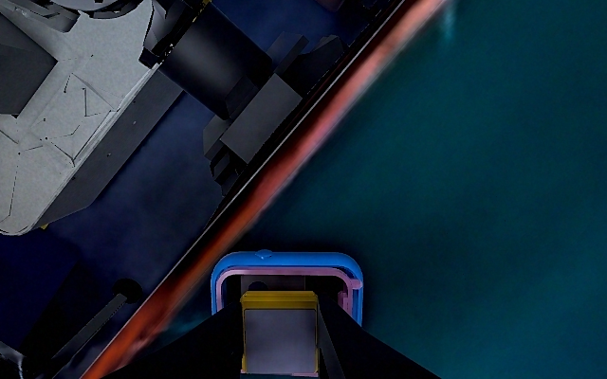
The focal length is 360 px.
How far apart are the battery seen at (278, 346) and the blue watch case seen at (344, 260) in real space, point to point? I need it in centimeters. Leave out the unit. 3.1
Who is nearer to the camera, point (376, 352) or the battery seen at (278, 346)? point (376, 352)
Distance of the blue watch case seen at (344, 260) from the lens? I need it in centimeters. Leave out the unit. 10.8
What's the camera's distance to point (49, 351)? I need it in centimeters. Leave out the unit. 94.9
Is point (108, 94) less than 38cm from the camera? no
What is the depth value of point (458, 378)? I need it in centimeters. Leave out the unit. 12.6
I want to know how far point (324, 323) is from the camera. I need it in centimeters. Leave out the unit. 7.5
